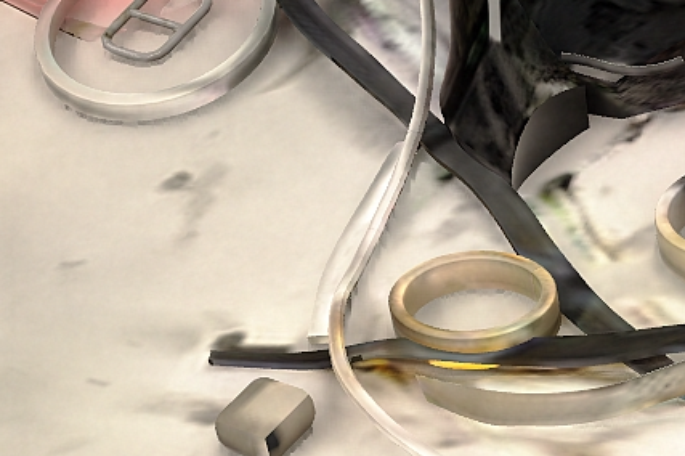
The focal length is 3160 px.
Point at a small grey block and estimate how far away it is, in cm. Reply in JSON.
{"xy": [260, 418], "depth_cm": 82.8}
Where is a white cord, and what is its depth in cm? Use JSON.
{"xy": [337, 350], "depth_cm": 83.5}
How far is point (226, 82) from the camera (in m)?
0.969
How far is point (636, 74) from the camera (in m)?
0.919
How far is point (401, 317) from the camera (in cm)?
85.6
